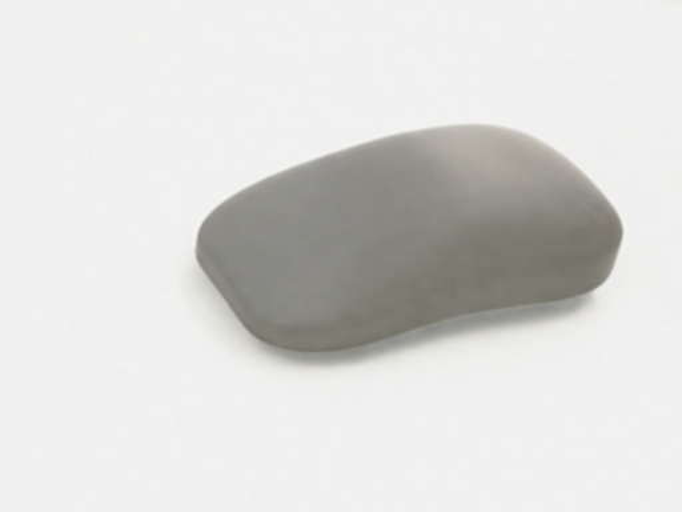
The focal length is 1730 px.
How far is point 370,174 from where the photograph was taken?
1.425 ft

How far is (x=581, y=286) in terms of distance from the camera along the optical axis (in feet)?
1.48

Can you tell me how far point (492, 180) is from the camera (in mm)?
436

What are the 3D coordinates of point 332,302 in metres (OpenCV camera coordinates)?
(-0.002, 0.011, 0.415)

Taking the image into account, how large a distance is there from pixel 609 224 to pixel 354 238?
7.3 centimetres

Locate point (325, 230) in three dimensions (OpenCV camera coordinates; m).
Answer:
(-0.004, -0.006, 0.424)

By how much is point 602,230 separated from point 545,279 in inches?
0.83

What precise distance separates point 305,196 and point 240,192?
0.02 m

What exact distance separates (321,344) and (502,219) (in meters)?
0.06

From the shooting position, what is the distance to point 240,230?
433mm

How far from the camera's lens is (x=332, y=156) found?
0.45 metres

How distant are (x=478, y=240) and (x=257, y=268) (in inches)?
2.17

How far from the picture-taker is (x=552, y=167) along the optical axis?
17.71 inches

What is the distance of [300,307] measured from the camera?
0.41 meters

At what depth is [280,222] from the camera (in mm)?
430

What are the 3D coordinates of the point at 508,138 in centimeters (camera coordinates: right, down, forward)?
(4.4, -3.1, 45.4)

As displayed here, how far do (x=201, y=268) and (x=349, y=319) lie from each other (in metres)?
0.05

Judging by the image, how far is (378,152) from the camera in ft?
1.45
